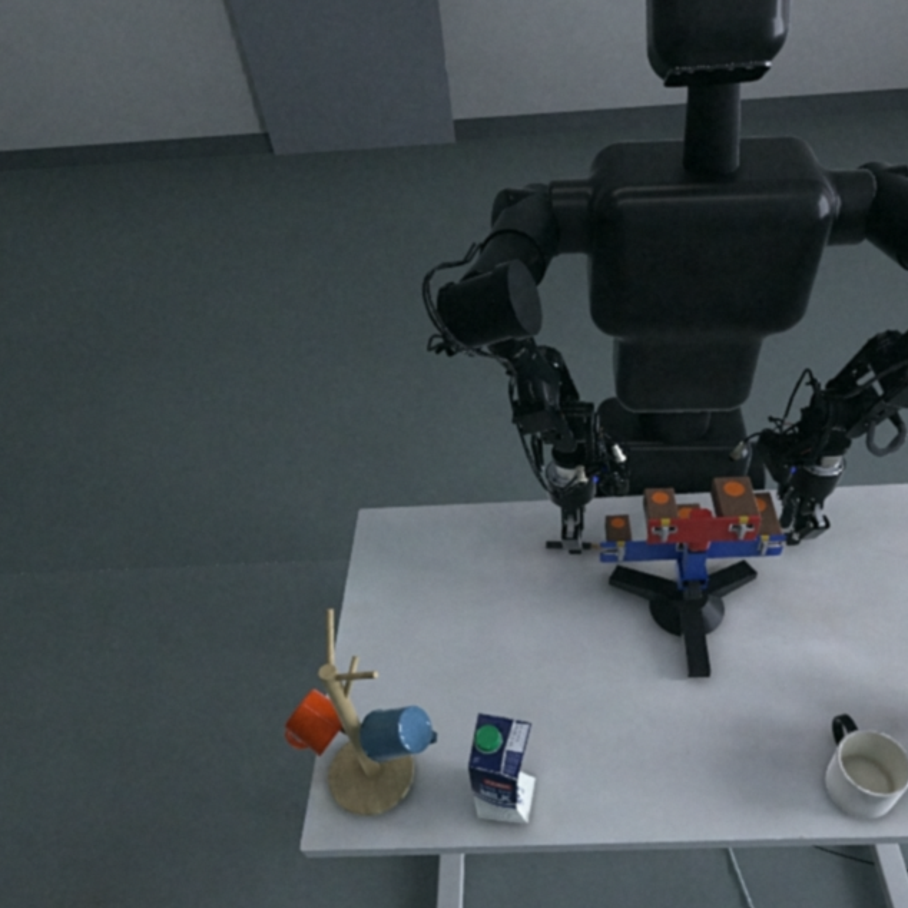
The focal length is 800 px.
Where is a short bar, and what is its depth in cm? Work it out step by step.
Position in the image: (703, 524)
Edge pixels: (647, 529), (757, 529)
Apparent span = 757 - 647 = 110 px
Actual span ~ 14.8 cm
Distance = focal length * actual span / apparent span = 800 * 14.8 / 110 = 107.6 cm
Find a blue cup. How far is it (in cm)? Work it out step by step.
Position in the image: (410, 722)
Edge pixels: (359, 740), (430, 723)
Apparent span = sqrt((430 - 359)**2 + (740 - 723)**2) = 73 px
Actual span ~ 8.9 cm
Distance = focal length * actual span / apparent span = 800 * 8.9 / 73 = 97.5 cm
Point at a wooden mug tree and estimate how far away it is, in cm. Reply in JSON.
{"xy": [348, 782], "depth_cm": 108.6}
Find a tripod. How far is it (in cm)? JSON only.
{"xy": [682, 617], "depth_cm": 120.0}
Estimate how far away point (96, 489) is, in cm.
261.1
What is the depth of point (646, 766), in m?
1.08
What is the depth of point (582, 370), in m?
2.85
